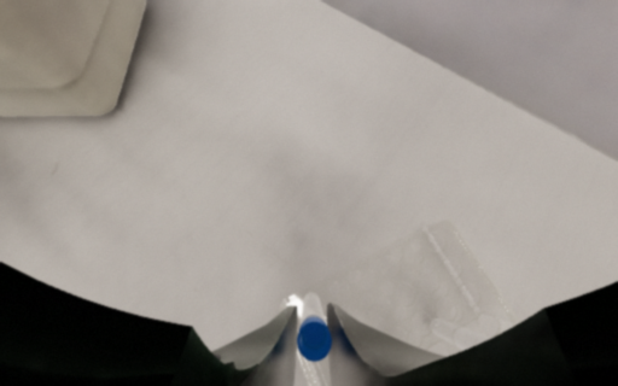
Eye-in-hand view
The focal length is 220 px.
real distance the blue capped test tube near column 312, row 311 to the spot at pixel column 338, row 221	94 millimetres
lens-to-spot at pixel column 58, row 44 distance	151 millimetres
camera depth of the blue capped test tube near column 312, row 311	99 millimetres
nearer of the spot at pixel column 371, row 47 and the spot at pixel column 69, row 360	The spot at pixel column 69, row 360
true distance the spot at pixel column 505, row 127 to the spot at pixel column 558, row 85	79 millimetres
Euclidean the spot at pixel column 58, row 44–the spot at pixel column 290, row 250	222 millimetres
farther from camera (the spot at pixel column 558, row 85 vs the spot at pixel column 290, row 250)	The spot at pixel column 558, row 85
measured depth of the spot at pixel column 505, row 127	219 millimetres
